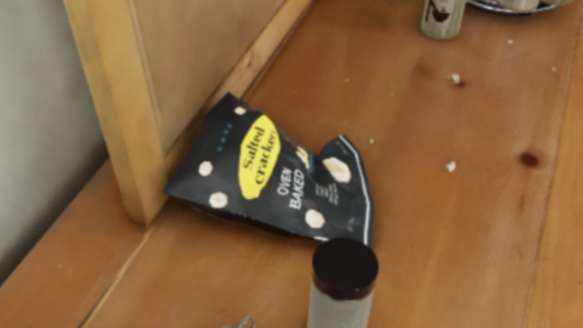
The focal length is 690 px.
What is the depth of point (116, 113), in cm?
52.7
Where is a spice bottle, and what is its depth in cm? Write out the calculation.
Position in the image: (341, 322)
Edge pixels: (308, 316), (366, 325)
Size in pixels = √((366 − 308)² + (325 − 316)²) = 59 px
True size ≈ 4.1 cm
Distance = focal length × true size ÷ size in pixels = 690 × 4.1 ÷ 59 = 47.9 cm
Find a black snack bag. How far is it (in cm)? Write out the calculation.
Position in the image: (284, 189)
Edge pixels: (195, 145), (374, 211)
Size in pixels = √((374 − 195)² + (211 − 145)²) = 191 px
True size ≈ 16.5 cm
Distance = focal length × true size ÷ size in pixels = 690 × 16.5 ÷ 191 = 59.6 cm
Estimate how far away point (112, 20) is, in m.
0.50
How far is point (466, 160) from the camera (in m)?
0.66
